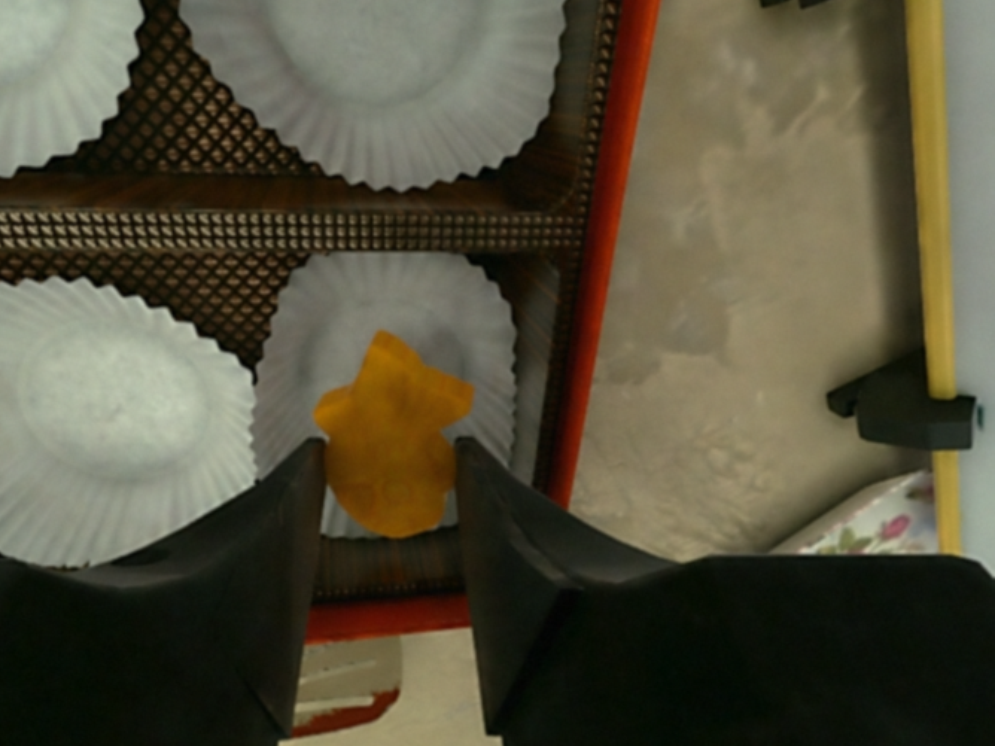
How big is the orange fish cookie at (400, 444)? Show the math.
Real size ≈ 4.1 cm
Endpoints: (323, 394), (454, 479)
Size in pixels = sqrt((454 - 323)^2 + (479 - 394)^2) = 156 px
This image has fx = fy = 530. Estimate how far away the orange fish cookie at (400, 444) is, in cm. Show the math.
Depth = focal length * real size / size in pixels = 530 * 4.1 / 156 = 13.9 cm
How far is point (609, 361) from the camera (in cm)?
18.9
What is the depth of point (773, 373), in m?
0.201
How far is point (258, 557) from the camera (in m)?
0.087
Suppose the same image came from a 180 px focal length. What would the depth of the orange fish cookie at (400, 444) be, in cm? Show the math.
Depth = focal length * real size / size in pixels = 180 * 4.1 / 156 = 4.7 cm
